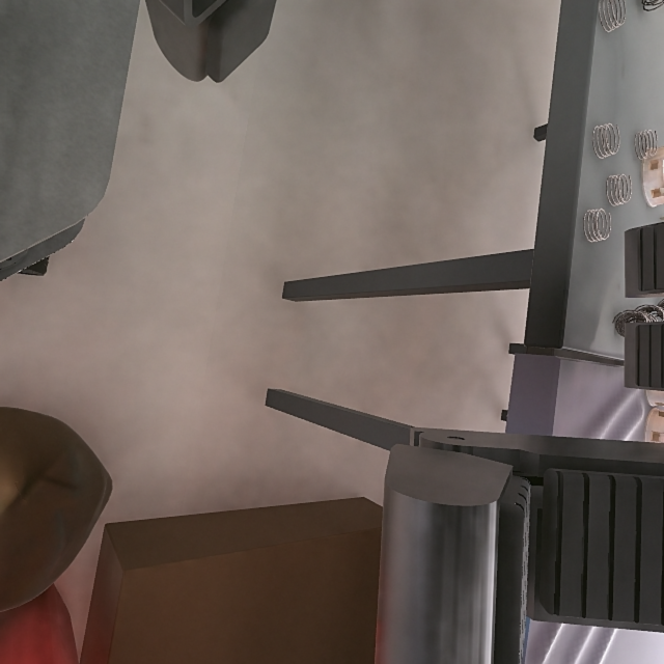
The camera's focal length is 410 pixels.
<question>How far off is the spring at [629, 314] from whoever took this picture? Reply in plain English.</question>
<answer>Roughly 417mm.</answer>
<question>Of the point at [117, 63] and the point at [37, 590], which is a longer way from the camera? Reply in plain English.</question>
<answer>The point at [37, 590] is the more distant one.</answer>
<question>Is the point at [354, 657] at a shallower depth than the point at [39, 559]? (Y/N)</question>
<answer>N</answer>
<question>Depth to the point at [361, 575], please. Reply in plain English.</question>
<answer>899mm from the camera.</answer>
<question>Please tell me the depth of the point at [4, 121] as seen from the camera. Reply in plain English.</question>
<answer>Somewhere near 337mm.</answer>
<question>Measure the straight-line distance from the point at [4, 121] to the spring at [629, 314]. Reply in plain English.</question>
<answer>That's roughly 592mm.</answer>
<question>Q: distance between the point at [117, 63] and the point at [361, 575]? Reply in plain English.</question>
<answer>968mm or so.</answer>
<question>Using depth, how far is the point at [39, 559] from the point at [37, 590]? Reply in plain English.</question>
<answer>The distance is about 67mm.</answer>
